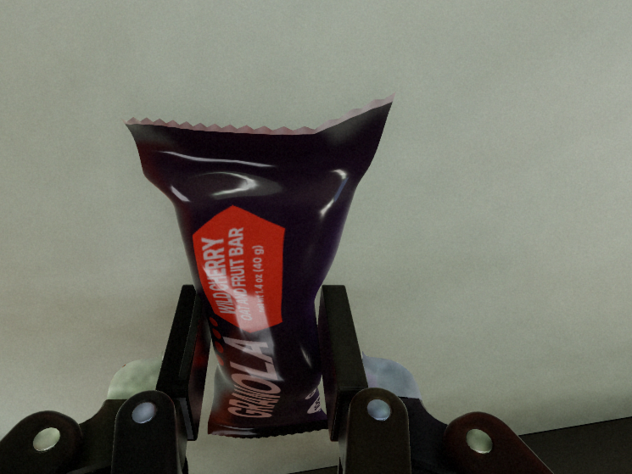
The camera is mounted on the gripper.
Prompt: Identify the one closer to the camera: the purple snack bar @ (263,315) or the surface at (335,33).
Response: purple snack bar @ (263,315)

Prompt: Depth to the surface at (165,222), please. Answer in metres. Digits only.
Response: 0.176

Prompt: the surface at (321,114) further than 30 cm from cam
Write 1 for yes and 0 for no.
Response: 0

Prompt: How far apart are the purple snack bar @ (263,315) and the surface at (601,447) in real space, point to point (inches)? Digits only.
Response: 13.6

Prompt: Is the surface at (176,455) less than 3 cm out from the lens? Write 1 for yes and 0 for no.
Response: 0

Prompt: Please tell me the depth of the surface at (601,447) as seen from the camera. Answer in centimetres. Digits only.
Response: 33.4

